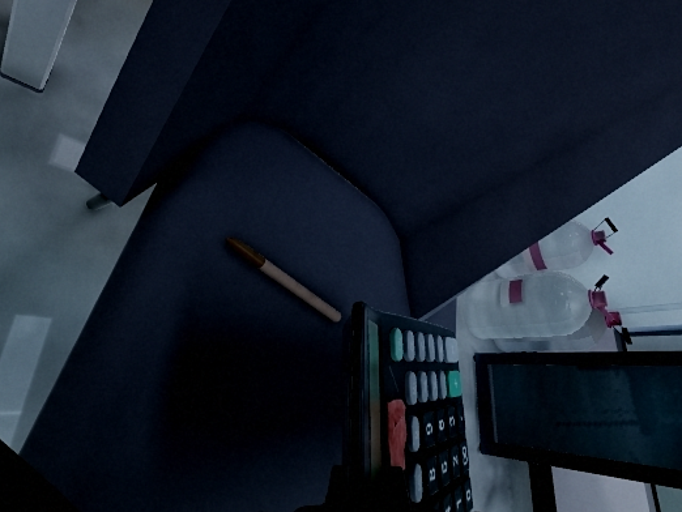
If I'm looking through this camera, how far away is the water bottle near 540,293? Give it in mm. about 1317 millimetres
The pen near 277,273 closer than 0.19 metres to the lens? no
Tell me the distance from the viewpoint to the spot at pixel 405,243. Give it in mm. about 435 millimetres
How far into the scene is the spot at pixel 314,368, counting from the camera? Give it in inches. about 12.3 inches
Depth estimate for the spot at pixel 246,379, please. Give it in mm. about 267 millimetres
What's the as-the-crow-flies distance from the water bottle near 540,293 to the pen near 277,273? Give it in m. about 1.318 metres
